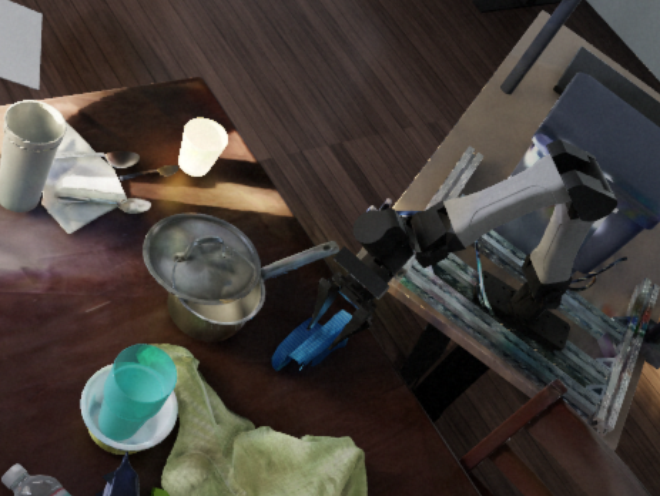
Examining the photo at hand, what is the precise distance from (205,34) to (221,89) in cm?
25.4

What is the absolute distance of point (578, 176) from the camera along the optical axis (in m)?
1.358

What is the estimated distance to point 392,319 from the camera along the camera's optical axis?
2697 millimetres

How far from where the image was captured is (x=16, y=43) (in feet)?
9.040

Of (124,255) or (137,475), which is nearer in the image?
(137,475)

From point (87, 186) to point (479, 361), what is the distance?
0.810 m

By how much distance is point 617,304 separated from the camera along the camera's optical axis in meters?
1.930

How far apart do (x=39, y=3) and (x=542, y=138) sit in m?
1.845

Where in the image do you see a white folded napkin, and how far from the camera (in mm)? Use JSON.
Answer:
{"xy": [69, 181], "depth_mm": 1581}

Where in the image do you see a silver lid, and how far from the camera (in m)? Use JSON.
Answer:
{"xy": [197, 267], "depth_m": 1.474}

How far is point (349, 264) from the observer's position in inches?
54.10

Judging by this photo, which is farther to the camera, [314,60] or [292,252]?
[314,60]

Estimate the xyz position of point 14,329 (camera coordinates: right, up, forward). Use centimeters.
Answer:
(-46.7, -12.1, 138.2)

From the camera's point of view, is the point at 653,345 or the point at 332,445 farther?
the point at 653,345

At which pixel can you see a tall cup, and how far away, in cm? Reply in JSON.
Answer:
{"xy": [30, 154], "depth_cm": 139.0}

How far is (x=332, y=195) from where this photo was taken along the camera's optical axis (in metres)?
2.904

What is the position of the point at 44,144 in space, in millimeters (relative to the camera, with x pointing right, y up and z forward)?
(-424, 154, 1376)

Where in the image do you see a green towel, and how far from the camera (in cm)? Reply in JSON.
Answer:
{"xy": [205, 479], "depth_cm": 129.3}

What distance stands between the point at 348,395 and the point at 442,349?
1.035 metres

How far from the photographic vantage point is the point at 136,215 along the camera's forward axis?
1595 mm

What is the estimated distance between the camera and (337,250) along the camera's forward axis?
5.194 feet
